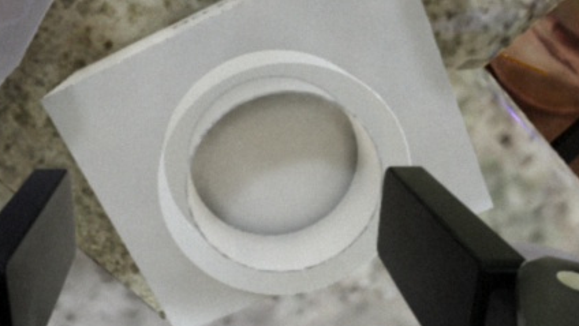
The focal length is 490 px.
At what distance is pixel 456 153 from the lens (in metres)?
0.239

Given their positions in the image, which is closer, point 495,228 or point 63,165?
point 63,165

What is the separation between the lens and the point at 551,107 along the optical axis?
4.239ft

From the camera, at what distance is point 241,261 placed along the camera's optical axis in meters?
0.208

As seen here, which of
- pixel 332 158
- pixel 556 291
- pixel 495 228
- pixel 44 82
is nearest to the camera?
pixel 556 291

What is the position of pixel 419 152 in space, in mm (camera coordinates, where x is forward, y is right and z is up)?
(235, 56, 6)

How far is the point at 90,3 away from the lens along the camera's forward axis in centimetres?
24.4

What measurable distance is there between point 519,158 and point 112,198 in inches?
9.38

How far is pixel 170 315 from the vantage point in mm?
245

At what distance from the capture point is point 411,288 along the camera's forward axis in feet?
0.323

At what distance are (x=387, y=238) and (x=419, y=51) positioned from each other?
13.0 cm

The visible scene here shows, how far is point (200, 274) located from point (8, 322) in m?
0.176

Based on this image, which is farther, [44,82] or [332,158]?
[44,82]

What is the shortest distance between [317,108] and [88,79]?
3.93 inches

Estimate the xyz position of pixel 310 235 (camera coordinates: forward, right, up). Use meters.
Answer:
(0.233, 0.008, -0.032)

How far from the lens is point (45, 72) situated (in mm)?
253

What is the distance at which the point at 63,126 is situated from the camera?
202 millimetres

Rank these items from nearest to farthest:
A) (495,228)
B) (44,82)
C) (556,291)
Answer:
(556,291) < (44,82) < (495,228)

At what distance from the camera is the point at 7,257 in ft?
0.212

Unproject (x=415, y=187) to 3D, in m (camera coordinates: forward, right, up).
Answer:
(0.098, 0.023, -0.004)

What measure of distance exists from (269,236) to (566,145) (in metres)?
1.155

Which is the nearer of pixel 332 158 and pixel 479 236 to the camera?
pixel 479 236
